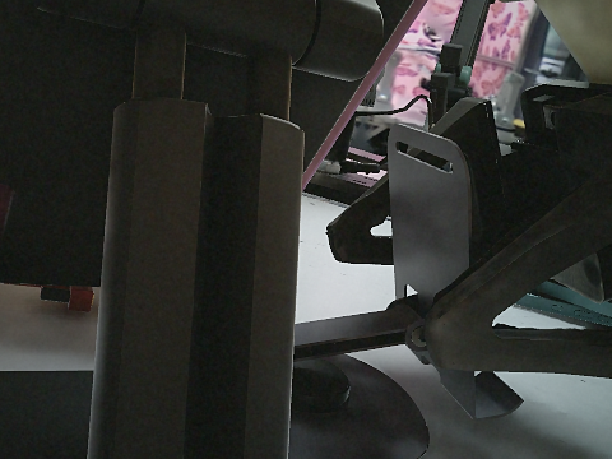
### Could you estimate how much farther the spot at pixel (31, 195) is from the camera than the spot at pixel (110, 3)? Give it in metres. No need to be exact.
0.04

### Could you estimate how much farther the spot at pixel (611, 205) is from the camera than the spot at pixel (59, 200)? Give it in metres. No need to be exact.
0.04

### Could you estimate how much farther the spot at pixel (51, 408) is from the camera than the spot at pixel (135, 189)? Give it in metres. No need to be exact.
0.08

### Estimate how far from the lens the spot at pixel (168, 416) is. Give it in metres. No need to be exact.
0.08

